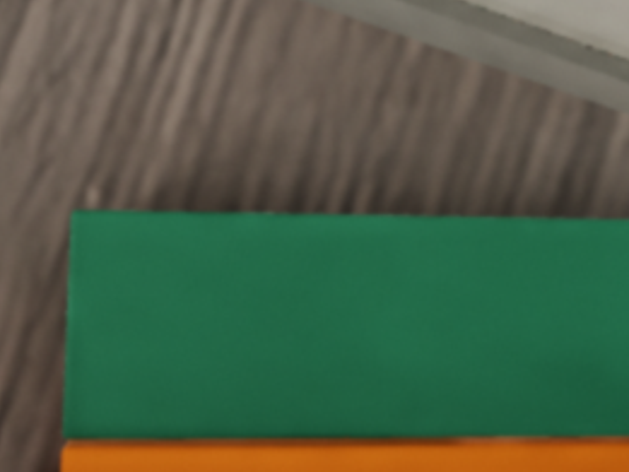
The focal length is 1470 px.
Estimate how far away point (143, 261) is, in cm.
11.4
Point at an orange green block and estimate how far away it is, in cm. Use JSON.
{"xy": [155, 299], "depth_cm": 11.4}
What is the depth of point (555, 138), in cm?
15.5
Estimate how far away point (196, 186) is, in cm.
14.9
